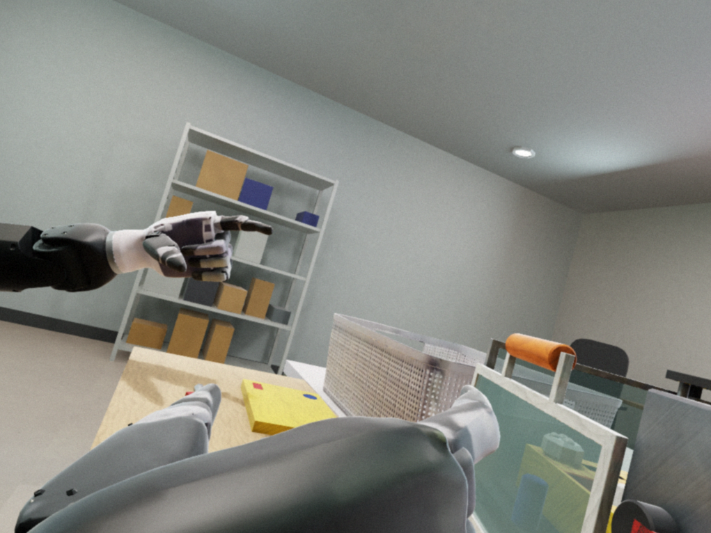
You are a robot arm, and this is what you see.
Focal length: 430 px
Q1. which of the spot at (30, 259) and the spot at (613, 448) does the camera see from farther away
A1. The spot at (30, 259).

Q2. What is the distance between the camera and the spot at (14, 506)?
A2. Roughly 134.1 cm.

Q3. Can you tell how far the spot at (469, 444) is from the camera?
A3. Roughly 11.6 cm.

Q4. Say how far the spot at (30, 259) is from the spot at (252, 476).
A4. Roughly 55.3 cm.

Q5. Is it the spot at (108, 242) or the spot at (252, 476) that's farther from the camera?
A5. The spot at (108, 242).

